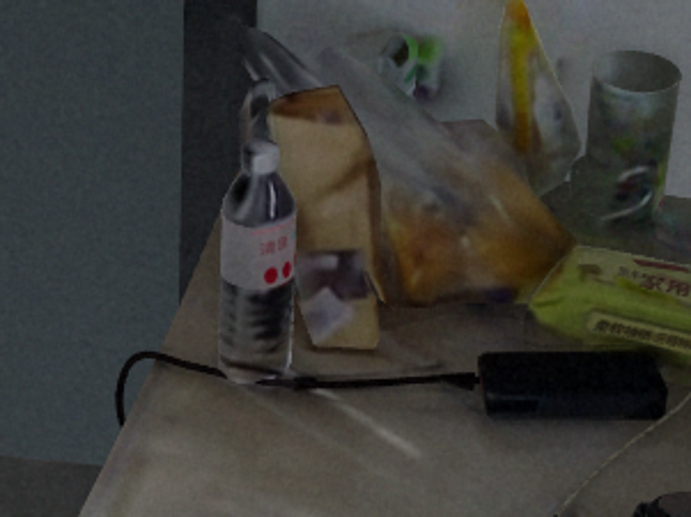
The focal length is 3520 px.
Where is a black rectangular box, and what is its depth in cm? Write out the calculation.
Pixel: (600, 398)
Edge pixels: (480, 384), (665, 384)
Span in the image = 665 - 480 = 185 px
True span ≈ 16.9 cm
Distance from the camera = focal length × true span / span in the image = 3520 × 16.9 / 185 = 321.6 cm
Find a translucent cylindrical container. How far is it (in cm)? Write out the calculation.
Pixel: (632, 182)
Edge pixels: (611, 222), (636, 51)
Span in the image = √((636 - 611)² + (222 - 51)²) = 173 px
True span ≈ 17.0 cm
Distance from the camera = focal length × true span / span in the image = 3520 × 17.0 / 173 = 345.9 cm
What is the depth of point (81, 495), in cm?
351.9
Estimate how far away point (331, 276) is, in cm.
320.0
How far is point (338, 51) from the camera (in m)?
3.489
